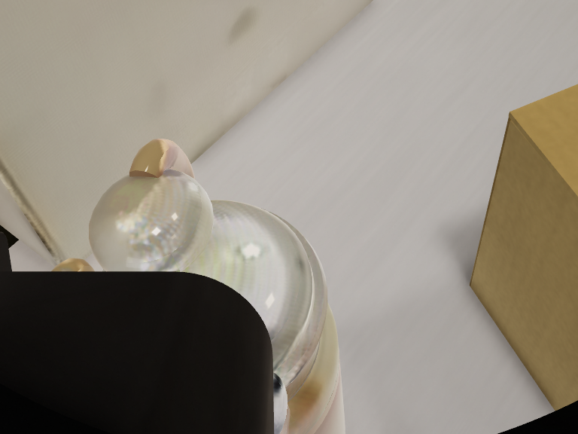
Please report the distance between the lens and the surface at 276,36. (in m) Round it. Format: JSON
Answer:
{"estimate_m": 0.44}
Under 0.2 metres from the camera, the surface at 59,252? Format: JSON
Answer:
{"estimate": false}
distance the surface at 59,252 and the surface at 285,367
(in m) Round it. Format: JSON
Answer:
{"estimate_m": 0.22}
Work out how far the surface at 539,209 is from the camera's viewpoint. (in m) Round it. Format: JSON
Answer:
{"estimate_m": 0.27}
Checking: how far is the surface at 16,208 from my camera right now (m)? Round it. Format: JSON
Answer:
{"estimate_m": 0.35}
Which is the closer of the two, the surface at 531,186 or the surface at 55,432? Format: JSON
Answer:
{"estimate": "surface at 55,432"}
